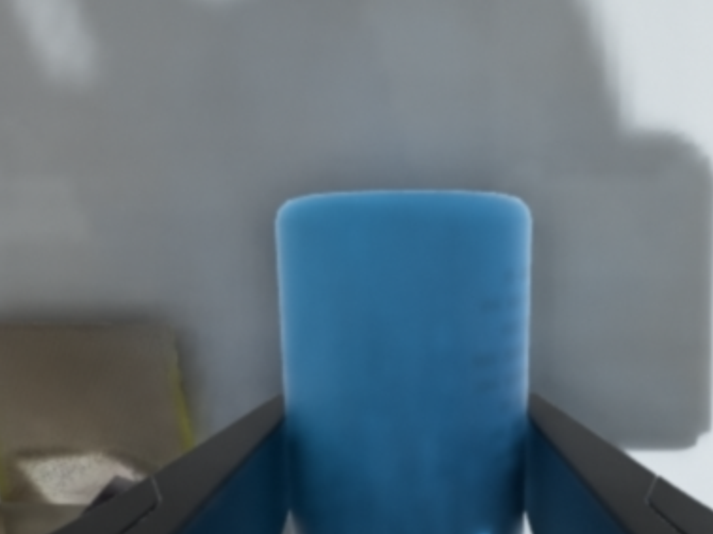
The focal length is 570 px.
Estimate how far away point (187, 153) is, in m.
0.12
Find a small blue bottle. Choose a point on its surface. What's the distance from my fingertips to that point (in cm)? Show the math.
Where the fingertips would meet: pixel (418, 408), depth ≈ 11.2 cm
Small blue bottle: pixel (417, 427), depth ≈ 8.1 cm
Forward = object depth − fingertip depth = 8.1 − 11.2 = -3.1 cm
Right of the fingertips ≈ 0.0 cm
Down from the fingertips ≈ -0.1 cm
Total distance = √(forward² + right² + down²) = √((-3.1)² + 0.0² + (-0.1)²) = 3.1 cm
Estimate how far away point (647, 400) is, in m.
0.13
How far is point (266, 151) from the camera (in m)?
0.12
